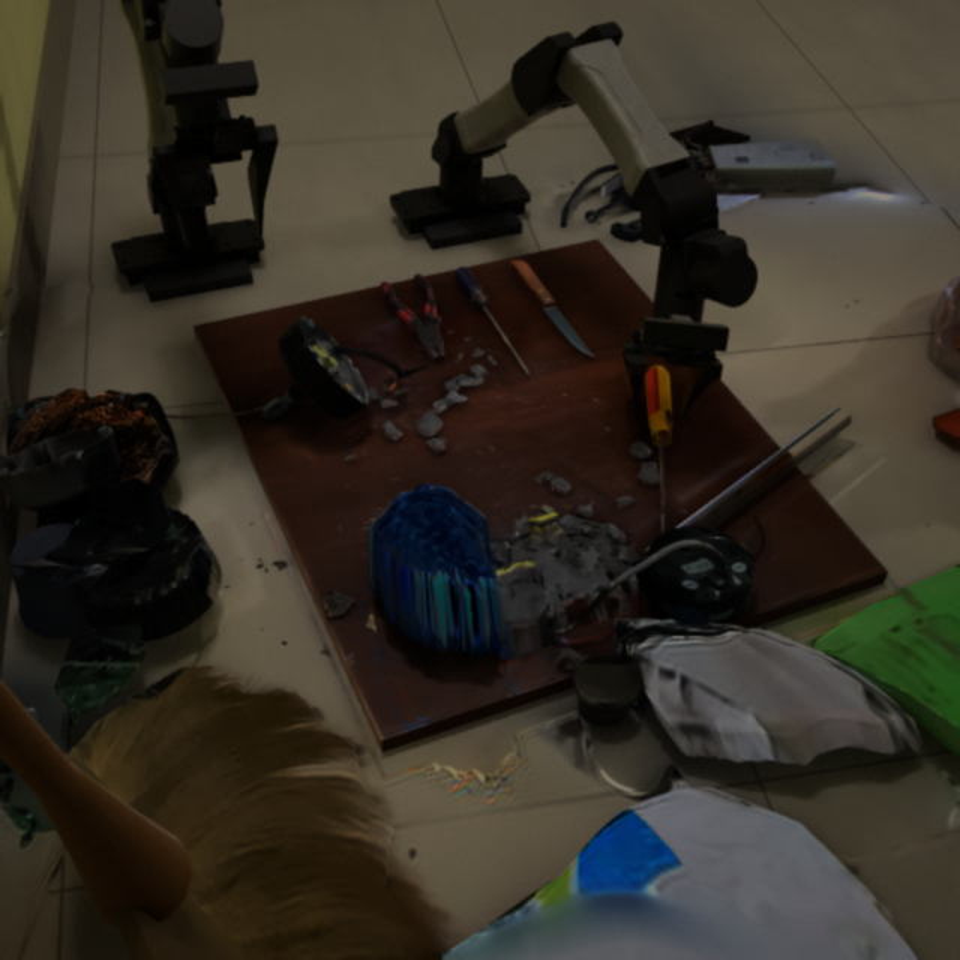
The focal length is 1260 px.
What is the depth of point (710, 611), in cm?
126.1
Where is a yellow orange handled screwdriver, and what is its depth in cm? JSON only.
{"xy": [663, 398], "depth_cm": 150.6}
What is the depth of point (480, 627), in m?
1.21
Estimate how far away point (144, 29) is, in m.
1.30
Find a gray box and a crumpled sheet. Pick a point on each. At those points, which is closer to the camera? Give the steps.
Gray box: at (816, 167), depth ~ 194.0 cm
Crumpled sheet: at (707, 704), depth ~ 117.2 cm
Depths: 117.2 < 194.0
Closer to the camera: crumpled sheet
